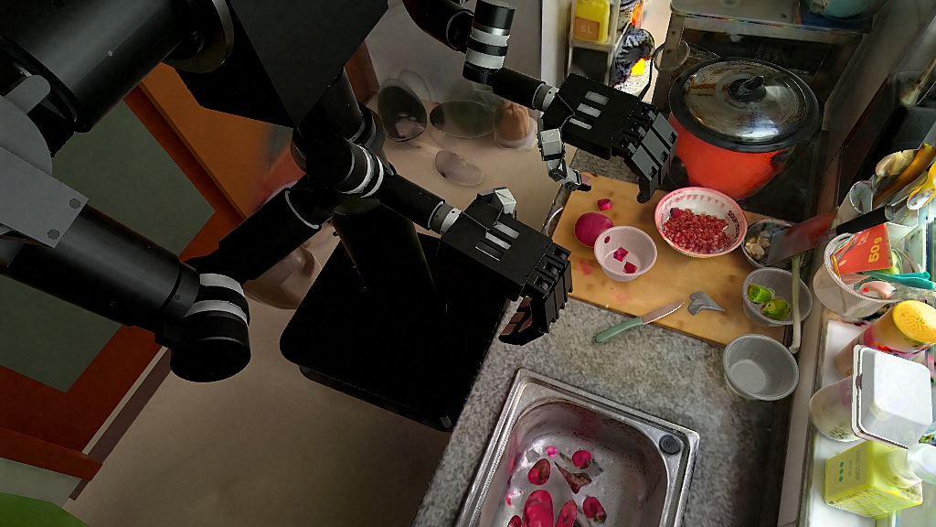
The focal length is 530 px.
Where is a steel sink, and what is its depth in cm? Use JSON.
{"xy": [632, 458], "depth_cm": 107.4}
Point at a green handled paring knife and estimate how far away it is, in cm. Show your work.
Pixel: (636, 320)
Edges: (595, 339), (684, 302)
Span in pixels = √((684 - 595)² + (339 - 302)²) = 96 px
Actual span ≈ 19.7 cm
Depth = focal length × actual span / span in pixels = 530 × 19.7 / 96 = 108.8 cm
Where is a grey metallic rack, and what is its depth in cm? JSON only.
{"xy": [706, 12], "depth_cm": 115.8}
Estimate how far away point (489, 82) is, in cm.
95.0
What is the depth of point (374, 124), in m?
0.965
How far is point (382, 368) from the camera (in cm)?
147.5
